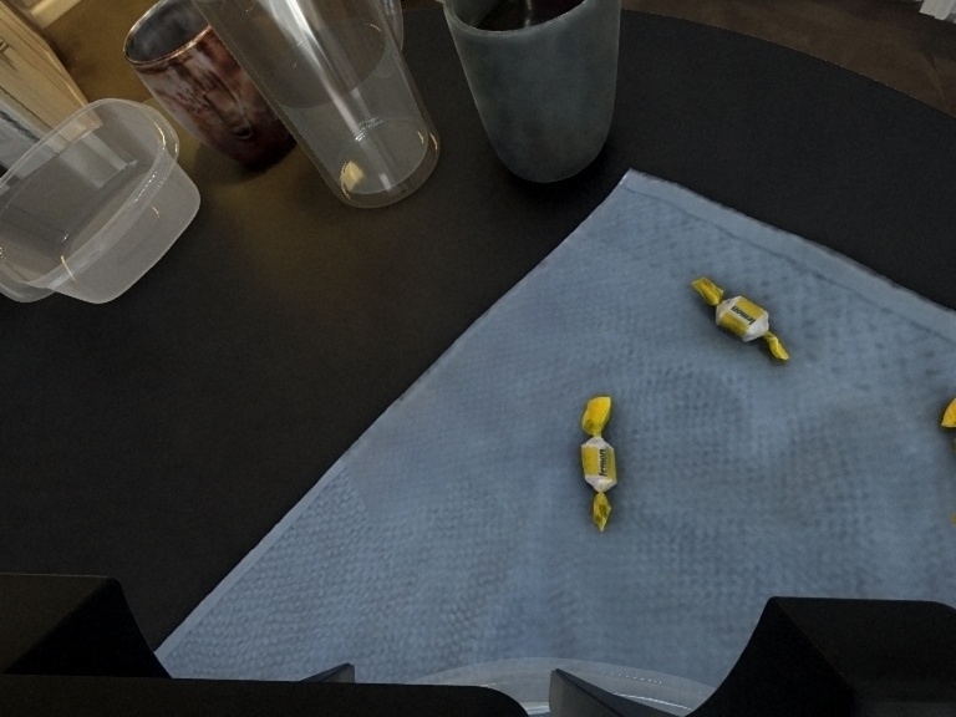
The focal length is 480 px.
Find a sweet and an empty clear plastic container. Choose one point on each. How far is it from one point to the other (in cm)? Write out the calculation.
Sweet: pixel (599, 462), depth: about 22.1 cm
Empty clear plastic container: pixel (87, 222), depth: about 44.9 cm
Gap across the image: about 45.3 cm
Depth gap = 44.9 - 22.1 = 22.8 cm
Total distance = sqrt(gap across the image^2 + depth gap^2) = sqrt(45.3^2 + 22.8^2) = 50.7 cm
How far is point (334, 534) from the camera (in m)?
0.254
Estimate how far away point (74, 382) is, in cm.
36.7
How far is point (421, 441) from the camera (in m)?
0.261
